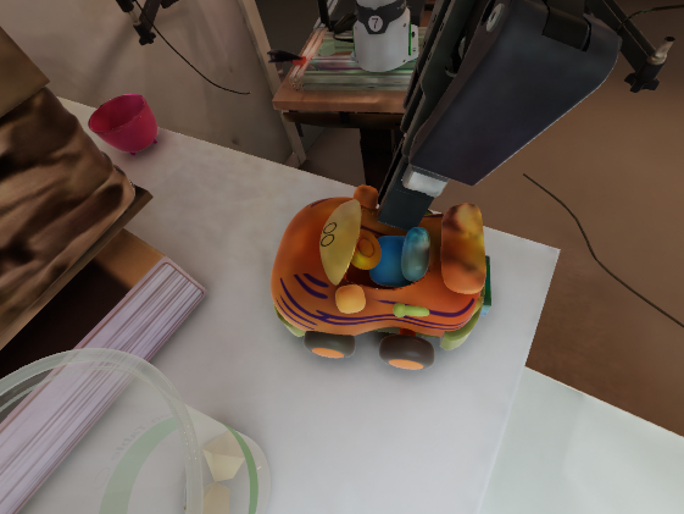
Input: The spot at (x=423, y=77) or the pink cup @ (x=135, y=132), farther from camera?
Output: pink cup @ (x=135, y=132)
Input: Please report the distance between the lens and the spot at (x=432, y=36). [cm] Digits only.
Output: 13.0
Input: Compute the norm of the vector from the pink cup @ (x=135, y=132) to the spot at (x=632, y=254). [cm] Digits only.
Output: 169.9
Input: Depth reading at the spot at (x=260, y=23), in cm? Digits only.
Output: 128.5
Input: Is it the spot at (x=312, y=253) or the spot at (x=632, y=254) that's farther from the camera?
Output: spot at (x=632, y=254)
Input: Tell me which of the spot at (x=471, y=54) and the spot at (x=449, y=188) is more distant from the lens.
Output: spot at (x=449, y=188)
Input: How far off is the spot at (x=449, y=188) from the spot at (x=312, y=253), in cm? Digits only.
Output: 160.5
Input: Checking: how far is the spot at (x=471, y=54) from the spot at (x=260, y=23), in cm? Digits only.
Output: 152.3
